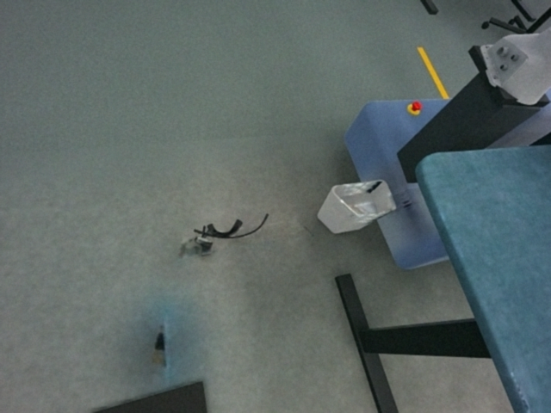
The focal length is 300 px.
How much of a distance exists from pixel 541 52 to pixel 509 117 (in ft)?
0.583

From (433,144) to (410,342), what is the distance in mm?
660

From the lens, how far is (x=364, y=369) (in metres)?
1.162

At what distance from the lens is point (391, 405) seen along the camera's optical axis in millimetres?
1108

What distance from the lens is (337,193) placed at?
1.255 m

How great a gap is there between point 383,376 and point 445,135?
920 millimetres

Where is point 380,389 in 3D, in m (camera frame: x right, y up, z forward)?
(0.400, -0.694, 1.124)

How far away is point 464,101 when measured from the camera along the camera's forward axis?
91.7cm

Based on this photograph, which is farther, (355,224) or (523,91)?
(355,224)

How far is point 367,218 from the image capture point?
1.227 meters

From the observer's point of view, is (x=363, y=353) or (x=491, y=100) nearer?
(x=491, y=100)

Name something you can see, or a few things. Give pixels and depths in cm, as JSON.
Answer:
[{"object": "bin", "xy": [371, 198], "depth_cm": 133.0}]

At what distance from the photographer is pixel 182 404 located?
0.975 m

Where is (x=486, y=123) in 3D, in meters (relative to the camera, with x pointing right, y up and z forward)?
(0.617, 0.242, 0.864)

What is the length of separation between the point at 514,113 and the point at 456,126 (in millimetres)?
146

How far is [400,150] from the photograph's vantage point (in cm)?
120.6

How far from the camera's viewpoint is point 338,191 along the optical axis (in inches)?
49.01

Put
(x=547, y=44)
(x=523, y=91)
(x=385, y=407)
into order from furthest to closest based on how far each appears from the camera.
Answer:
(x=385, y=407)
(x=523, y=91)
(x=547, y=44)
